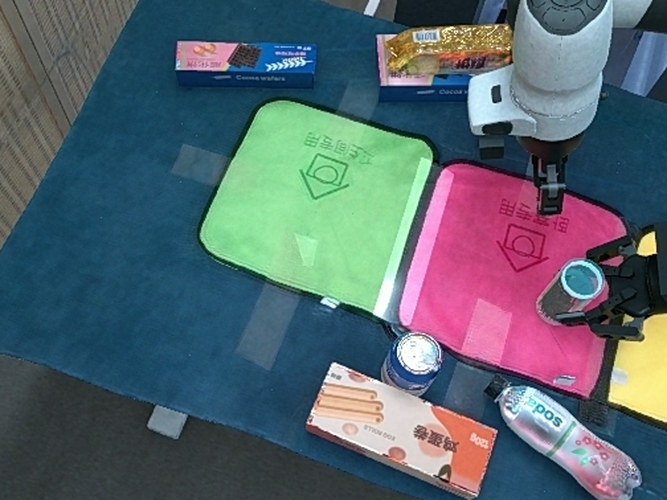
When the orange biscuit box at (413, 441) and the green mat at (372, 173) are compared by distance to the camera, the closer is the orange biscuit box.
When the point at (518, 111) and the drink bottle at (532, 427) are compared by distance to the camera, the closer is the point at (518, 111).
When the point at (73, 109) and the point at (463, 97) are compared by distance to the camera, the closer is the point at (463, 97).
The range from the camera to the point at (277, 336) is 106.5 centimetres.
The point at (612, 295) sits 101.3 centimetres from the camera.
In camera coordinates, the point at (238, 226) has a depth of 112.5 centimetres.
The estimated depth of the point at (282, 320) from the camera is 107.4 centimetres.
